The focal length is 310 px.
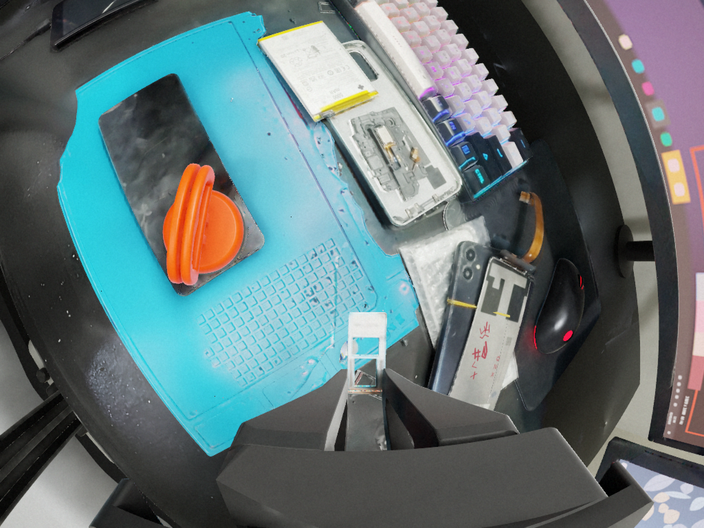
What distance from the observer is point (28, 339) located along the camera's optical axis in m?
0.582

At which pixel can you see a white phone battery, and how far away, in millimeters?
(334, 82), 223 millimeters

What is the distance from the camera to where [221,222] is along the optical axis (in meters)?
0.184

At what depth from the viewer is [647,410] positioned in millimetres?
576

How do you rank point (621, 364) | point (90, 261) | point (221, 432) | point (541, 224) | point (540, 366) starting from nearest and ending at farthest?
1. point (90, 261)
2. point (221, 432)
3. point (541, 224)
4. point (540, 366)
5. point (621, 364)

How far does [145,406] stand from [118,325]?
0.069m

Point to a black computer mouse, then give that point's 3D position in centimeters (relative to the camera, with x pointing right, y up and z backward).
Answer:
(564, 322), at (23.9, -6.6, -28.8)

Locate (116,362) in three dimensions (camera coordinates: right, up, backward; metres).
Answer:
(-0.184, -0.077, -0.184)

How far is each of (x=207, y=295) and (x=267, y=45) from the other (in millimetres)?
209

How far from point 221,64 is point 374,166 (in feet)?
0.519

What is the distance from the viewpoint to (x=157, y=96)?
179 millimetres

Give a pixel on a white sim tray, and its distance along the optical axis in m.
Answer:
(373, 320), 0.126 m

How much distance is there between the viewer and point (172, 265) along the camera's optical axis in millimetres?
133

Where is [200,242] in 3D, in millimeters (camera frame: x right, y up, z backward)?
(-86, 12, -160)

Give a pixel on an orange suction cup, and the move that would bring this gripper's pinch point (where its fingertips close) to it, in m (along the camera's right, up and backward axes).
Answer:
(199, 248), offset (-0.092, 0.060, -0.030)

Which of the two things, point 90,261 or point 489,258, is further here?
point 489,258

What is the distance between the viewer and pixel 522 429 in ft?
1.049

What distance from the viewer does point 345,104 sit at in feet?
0.737

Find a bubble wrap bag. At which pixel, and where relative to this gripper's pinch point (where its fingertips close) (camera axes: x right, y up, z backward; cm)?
(423, 268), offset (5.4, 4.8, -12.6)

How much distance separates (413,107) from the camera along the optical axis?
246mm

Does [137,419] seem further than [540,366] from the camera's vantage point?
No

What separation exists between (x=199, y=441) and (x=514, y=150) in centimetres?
38.9
